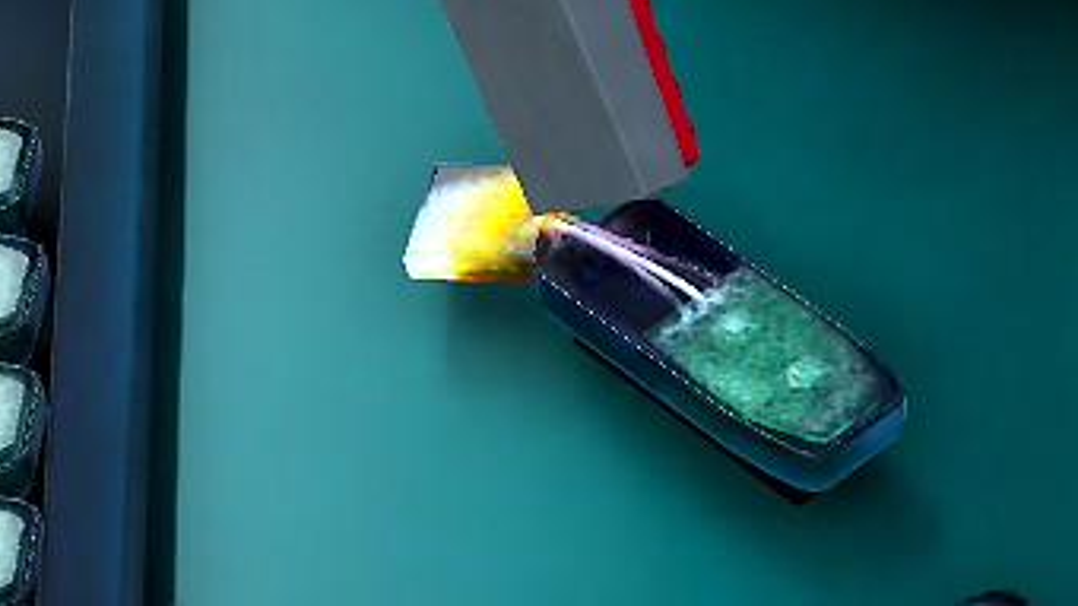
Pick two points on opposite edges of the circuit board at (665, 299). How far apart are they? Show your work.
Actual span ≈ 2.0 cm
Endpoints: (619, 377), (708, 229)
Span in pixels = √((708 − 619)² + (377 − 229)²) = 173 px
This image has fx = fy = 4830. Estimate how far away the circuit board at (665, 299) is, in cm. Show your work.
Depth = focal length × actual span ÷ span in pixels = 4830 × 2.0 ÷ 173 = 55.8 cm
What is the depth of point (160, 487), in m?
0.557
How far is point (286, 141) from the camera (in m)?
0.599
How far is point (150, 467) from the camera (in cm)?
55.9
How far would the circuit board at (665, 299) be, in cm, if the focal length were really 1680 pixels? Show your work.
Depth = focal length × actual span ÷ span in pixels = 1680 × 2.0 ÷ 173 = 19.4 cm
